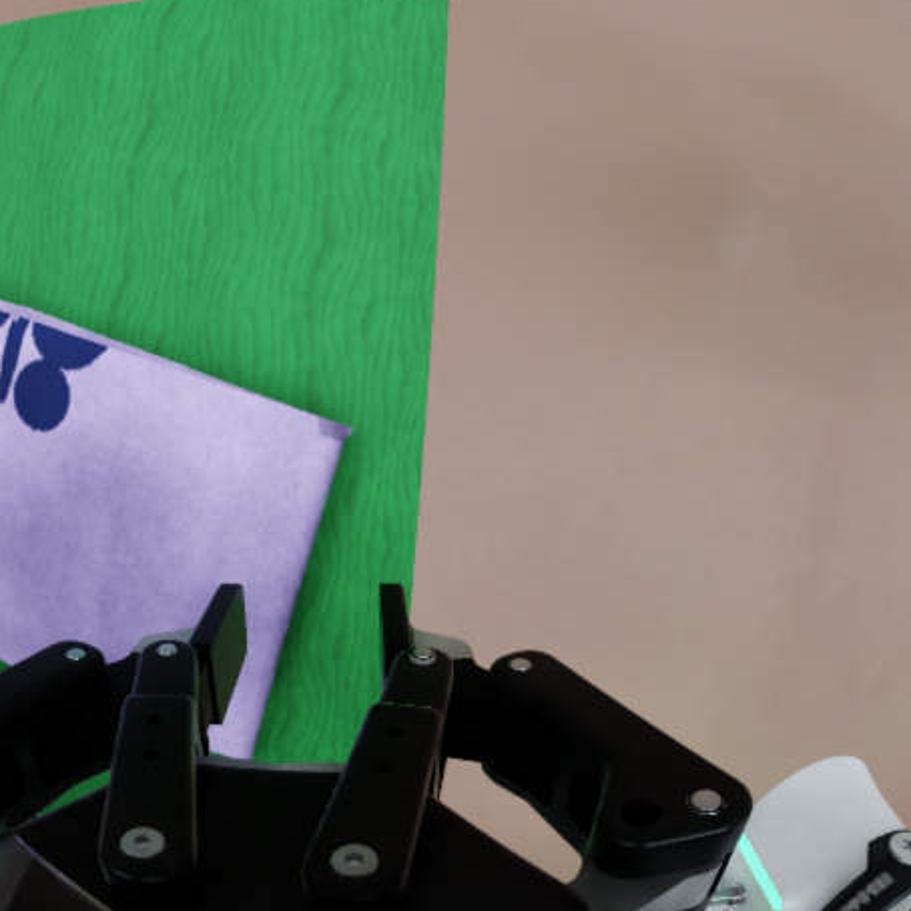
### Shift needed to aim at the spot at (x=229, y=334), excluding any forward motion?
(A) left 1.4 inches / down 3.0 inches
(B) right 1.4 inches / up 3.0 inches
(C) right 1.4 inches / down 3.0 inches
(D) left 1.4 inches / up 3.0 inches
(D) left 1.4 inches / up 3.0 inches

### Shift needed to aim at the spot at (x=83, y=149), excluding any forward motion?
(A) left 4.1 inches / up 6.1 inches
(B) right 4.1 inches / down 6.1 inches
(C) right 4.1 inches / up 6.1 inches
(D) left 4.1 inches / down 6.1 inches
(A) left 4.1 inches / up 6.1 inches

### Would lining up on the spot at (x=13, y=552) mean heading right?
(A) No
(B) Yes
(A) No

### What's the forward offset of the spot at (x=13, y=552) from the fingertips along the tool axis?
(A) 4.0 inches
(B) 2.5 inches
(C) 6.4 inches
(B) 2.5 inches

